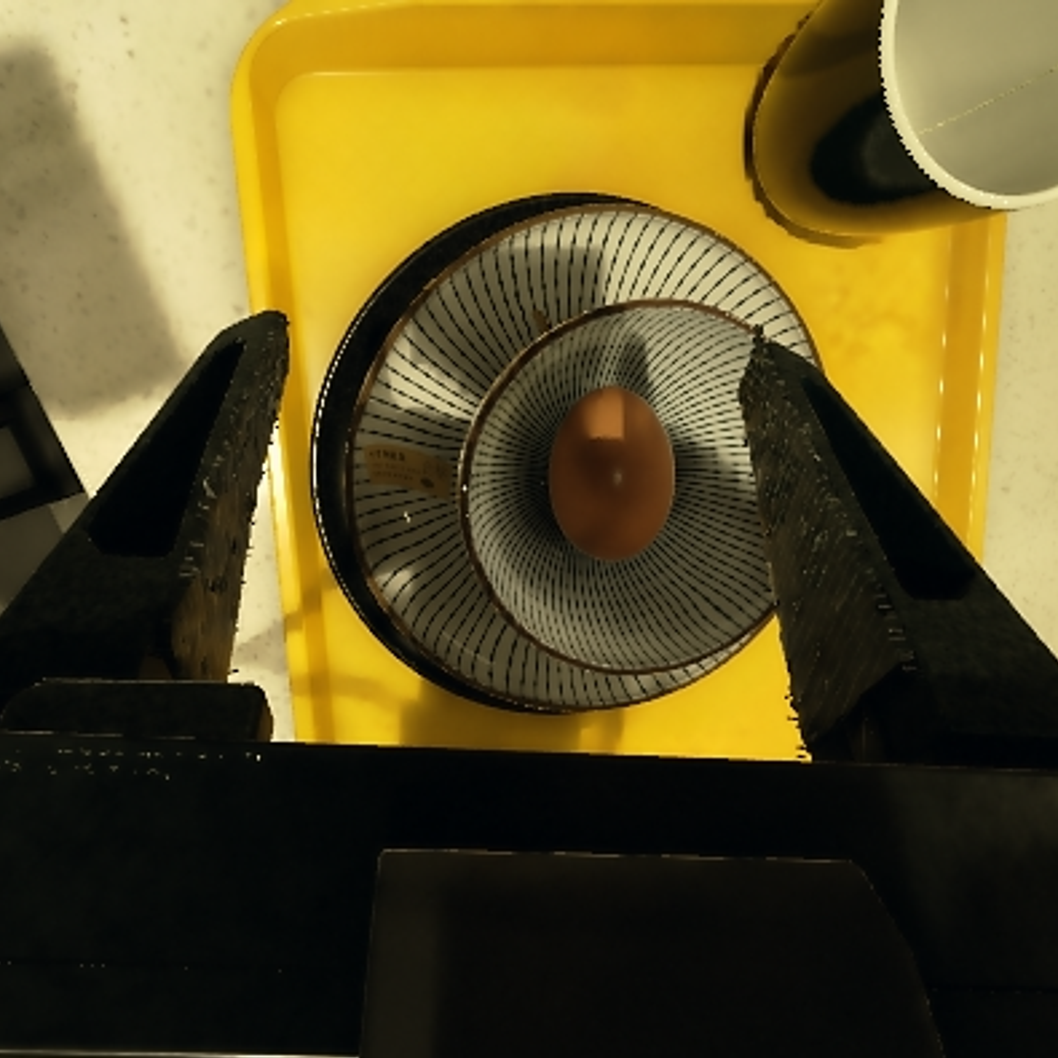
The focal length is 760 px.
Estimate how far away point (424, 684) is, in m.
0.321
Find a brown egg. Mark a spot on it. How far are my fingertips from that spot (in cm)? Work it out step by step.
Where the fingertips would meet: at (517, 371), depth ~ 12.1 cm
Brown egg: at (587, 483), depth ~ 24.4 cm
Forward = object depth - fingertip depth = 24.4 - 12.1 = 12.3 cm
Right of the fingertips ~ 3.2 cm
Down from the fingertips ~ 0.9 cm
Distance = sqrt(forward**2 + right**2 + down**2) = sqrt(12.3**2 + 3.2**2 + 0.9**2) = 12.7 cm
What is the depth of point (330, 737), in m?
0.317
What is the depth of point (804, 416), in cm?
10.1
